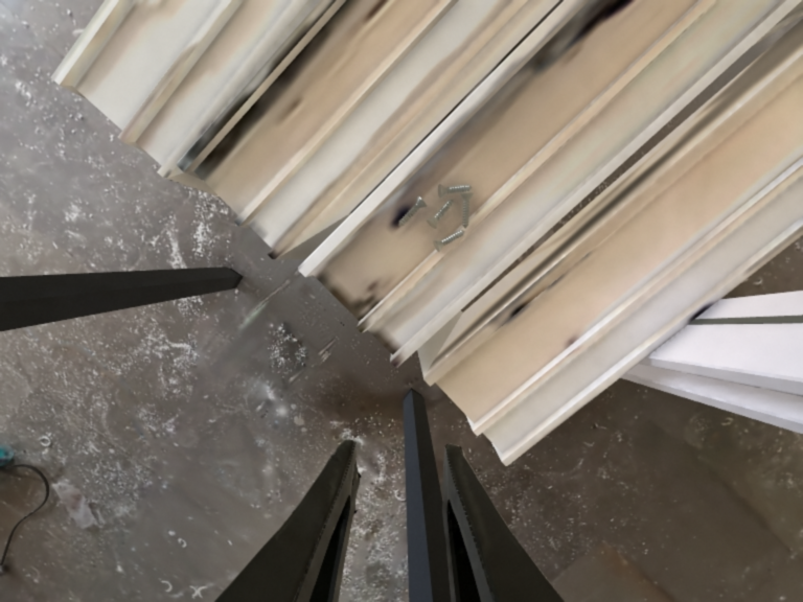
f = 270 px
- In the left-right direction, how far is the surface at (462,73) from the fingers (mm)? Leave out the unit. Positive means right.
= 32
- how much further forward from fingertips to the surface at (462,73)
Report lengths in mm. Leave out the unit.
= 133
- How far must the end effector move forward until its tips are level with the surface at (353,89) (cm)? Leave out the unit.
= 12.3
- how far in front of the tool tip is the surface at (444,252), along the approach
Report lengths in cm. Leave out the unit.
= 9.7
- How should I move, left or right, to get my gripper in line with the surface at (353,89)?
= left
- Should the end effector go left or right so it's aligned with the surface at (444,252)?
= right
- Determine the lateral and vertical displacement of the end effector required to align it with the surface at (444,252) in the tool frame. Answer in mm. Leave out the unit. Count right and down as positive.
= 24, -46
